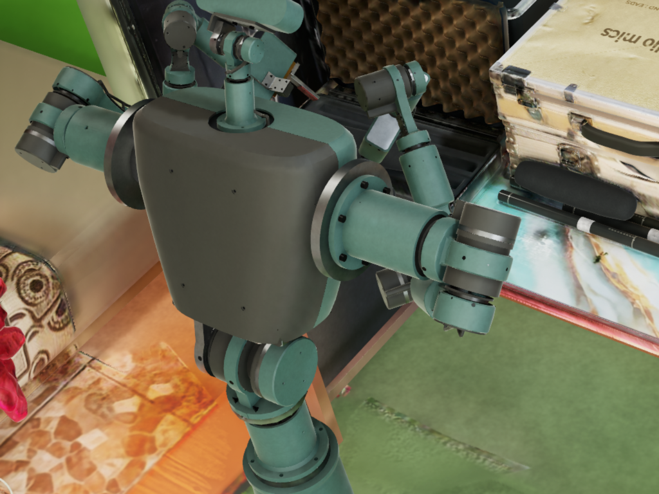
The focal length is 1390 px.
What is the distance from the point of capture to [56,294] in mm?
3330

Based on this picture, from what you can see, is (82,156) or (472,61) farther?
(472,61)

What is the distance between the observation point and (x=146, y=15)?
2.437m

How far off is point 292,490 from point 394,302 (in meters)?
0.370

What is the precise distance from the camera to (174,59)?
2.350 meters

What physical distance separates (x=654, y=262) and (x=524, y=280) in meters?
0.210

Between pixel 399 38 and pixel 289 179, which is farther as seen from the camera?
pixel 399 38

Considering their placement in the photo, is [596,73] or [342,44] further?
[342,44]

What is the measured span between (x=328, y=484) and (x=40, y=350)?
1.348 metres

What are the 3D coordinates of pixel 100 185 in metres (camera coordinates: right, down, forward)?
(-0.571, -0.153, 3.468)

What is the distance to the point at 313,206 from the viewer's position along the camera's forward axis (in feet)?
6.027

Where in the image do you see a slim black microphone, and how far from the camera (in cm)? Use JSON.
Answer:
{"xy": [587, 223], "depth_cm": 231.5}

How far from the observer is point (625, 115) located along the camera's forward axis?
216.1cm

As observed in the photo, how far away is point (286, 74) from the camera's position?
96.02 inches

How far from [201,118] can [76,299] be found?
5.151 ft

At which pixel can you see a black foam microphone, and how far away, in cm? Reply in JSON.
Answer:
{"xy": [584, 197], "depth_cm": 230.4}

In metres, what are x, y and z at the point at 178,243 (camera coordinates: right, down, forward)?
(-0.214, -0.005, 1.978)

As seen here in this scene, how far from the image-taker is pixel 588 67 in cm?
224.5

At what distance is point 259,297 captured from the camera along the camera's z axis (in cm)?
192.5
